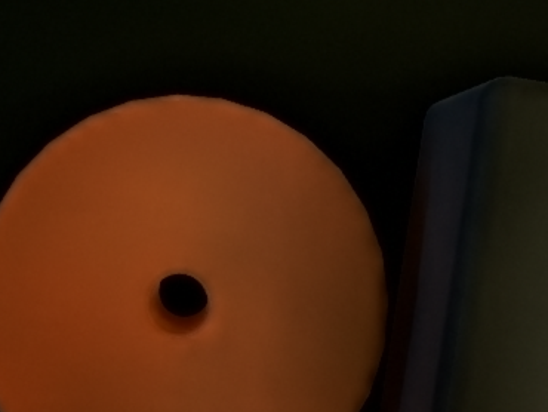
<question>Give the depth of the spot at (516, 391) relative to the camera.</question>
<answer>67 mm</answer>
<question>Is the spot at (246, 103) at less than 50 mm from the camera? Return a boolean.</question>
<answer>false</answer>
<question>Taking depth into account, what's the distance between the spot at (362, 320) and the spot at (516, 391)?</question>
<answer>16 mm</answer>
<question>Please give distance of the spot at (33, 169) from the spot at (246, 103).</question>
<answer>23 mm</answer>
<question>The spot at (479, 261) or the spot at (139, 82), farther from camera?</question>
<answer>the spot at (139, 82)</answer>
<question>Depth of the spot at (33, 169) from the viewer?</question>
<answer>77 mm</answer>
<question>Give me the direct distance from the spot at (479, 261) to the spot at (139, 82).</question>
<answer>39 mm</answer>
<question>Need depth of the spot at (362, 320) from the camera.</question>
<answer>79 mm</answer>
